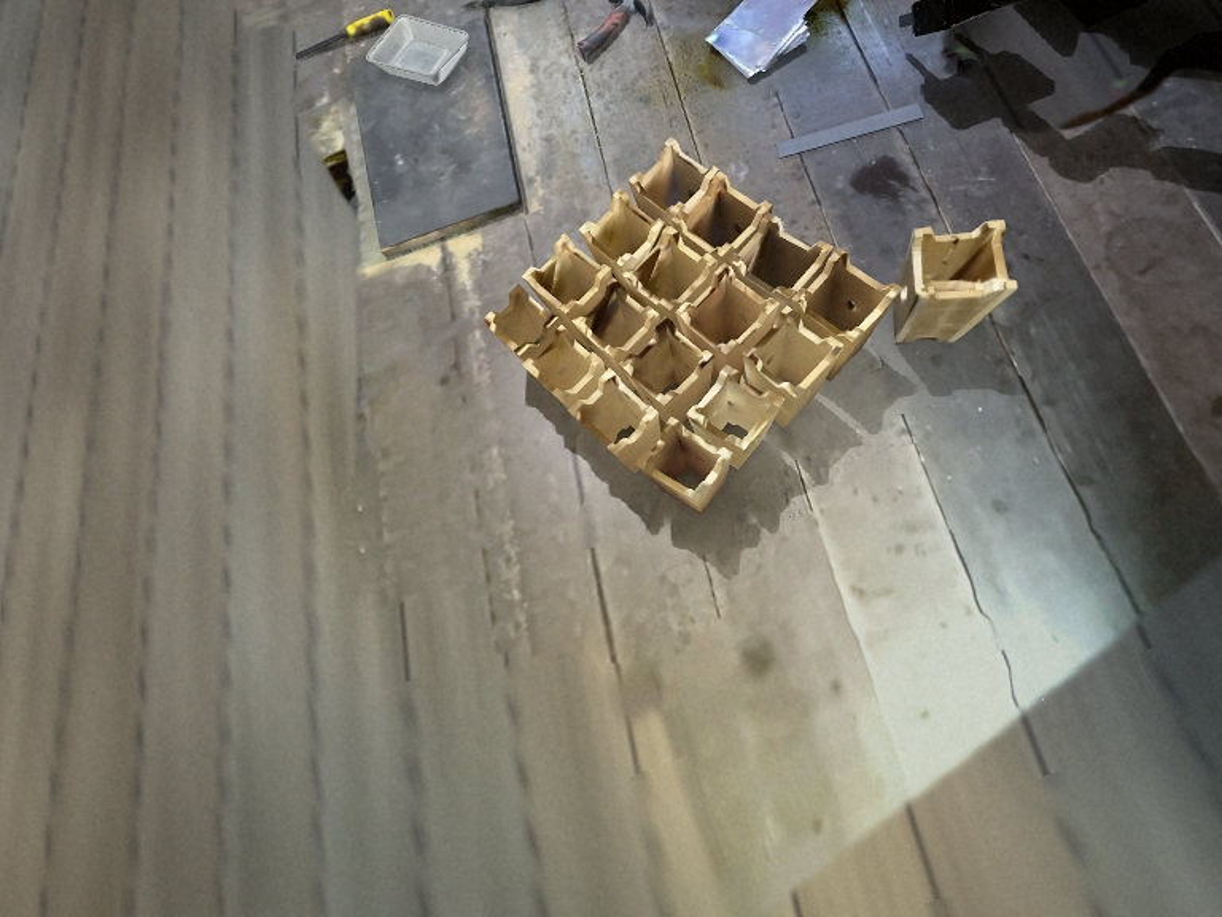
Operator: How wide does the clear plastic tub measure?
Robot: 12.8 cm
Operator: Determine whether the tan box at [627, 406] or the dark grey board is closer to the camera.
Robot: the tan box
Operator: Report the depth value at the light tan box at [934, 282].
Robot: 78.4 cm
